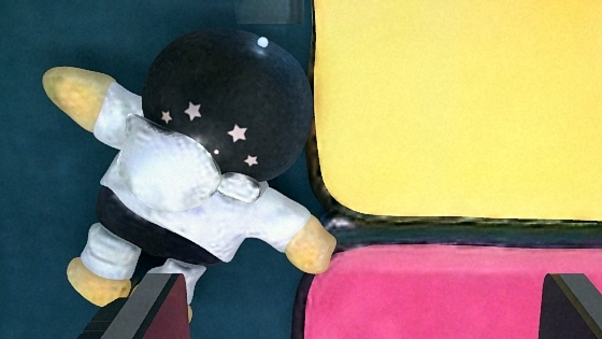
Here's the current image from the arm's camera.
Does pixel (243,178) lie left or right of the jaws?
left
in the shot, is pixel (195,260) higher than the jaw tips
yes
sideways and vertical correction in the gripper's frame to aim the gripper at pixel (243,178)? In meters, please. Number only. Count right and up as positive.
(-0.055, -0.029)
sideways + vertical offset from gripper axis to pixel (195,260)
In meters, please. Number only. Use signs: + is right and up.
(-0.089, -0.085)
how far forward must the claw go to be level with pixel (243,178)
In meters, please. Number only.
0.222
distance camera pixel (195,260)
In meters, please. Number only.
0.416
